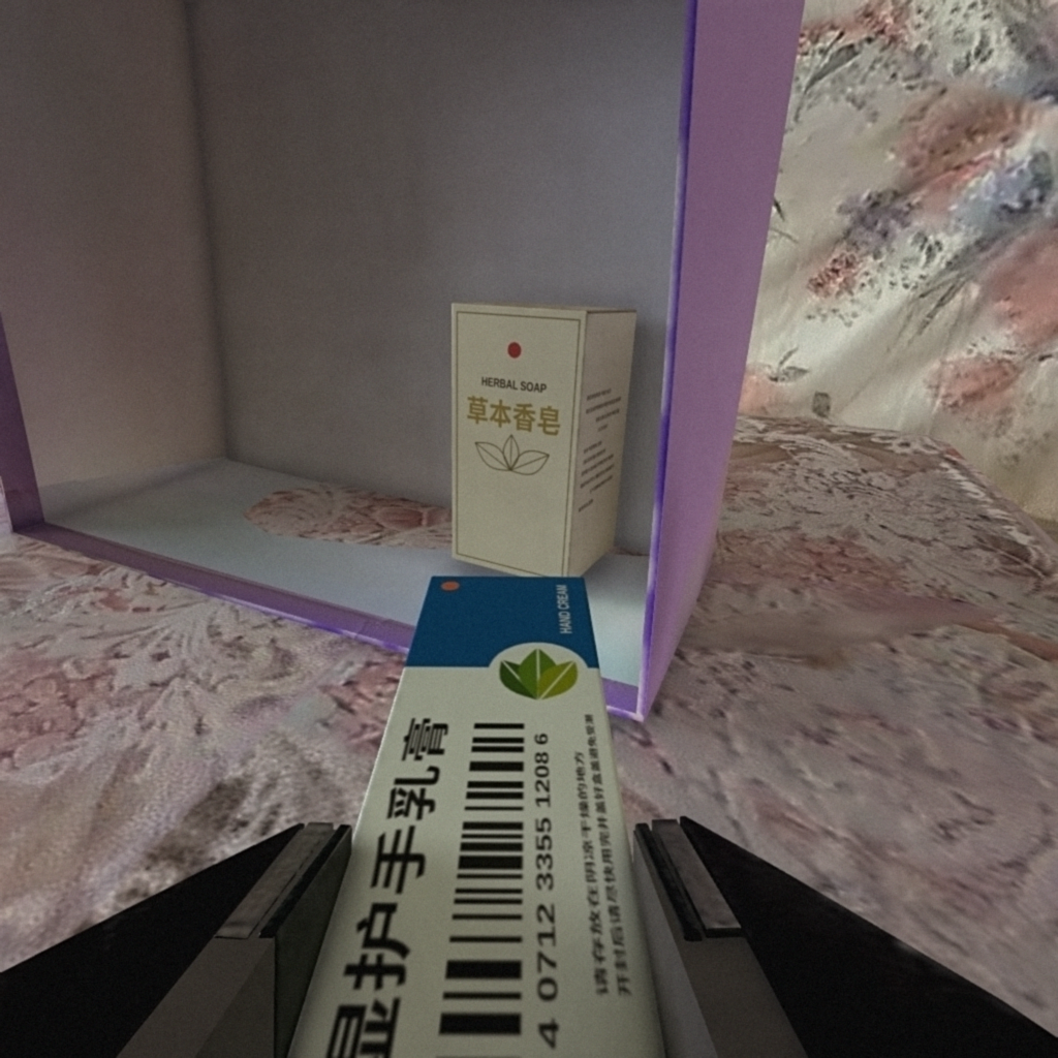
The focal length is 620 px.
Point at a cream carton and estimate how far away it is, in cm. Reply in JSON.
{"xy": [524, 501], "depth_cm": 22.6}
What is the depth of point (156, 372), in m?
0.331
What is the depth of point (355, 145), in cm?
28.8
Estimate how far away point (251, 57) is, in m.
0.300
